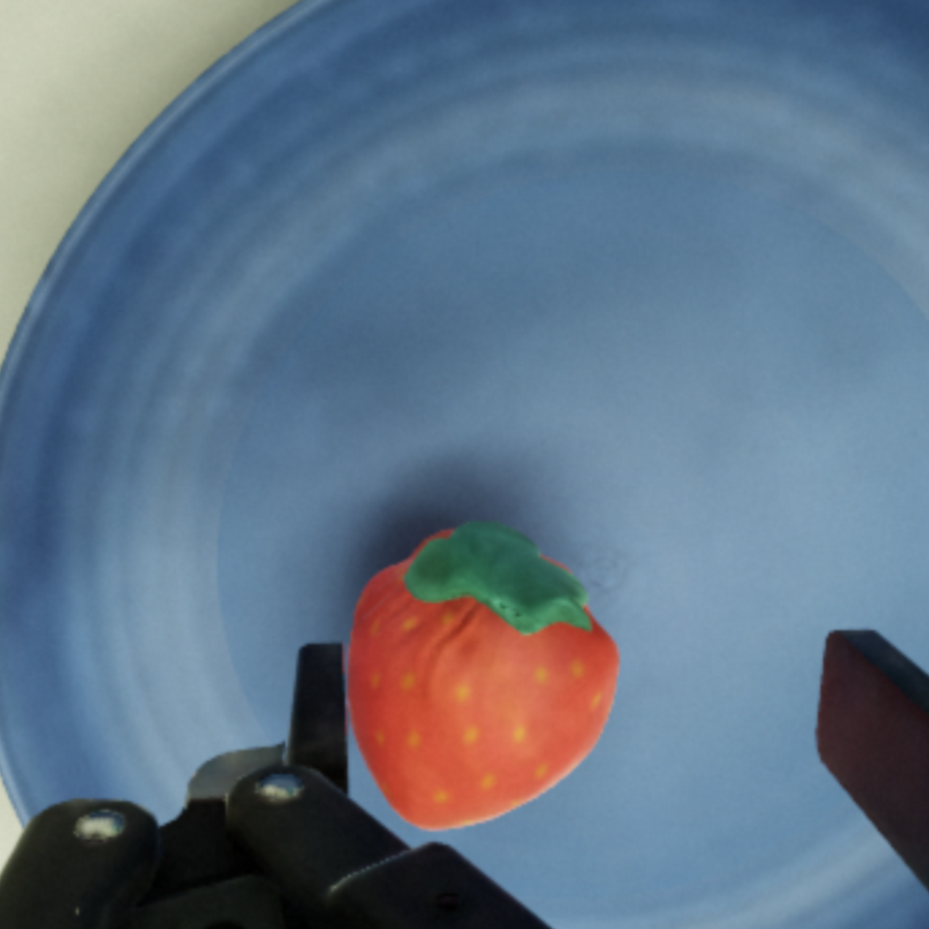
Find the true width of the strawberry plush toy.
approximately 4.9 cm
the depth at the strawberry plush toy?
approximately 18.1 cm
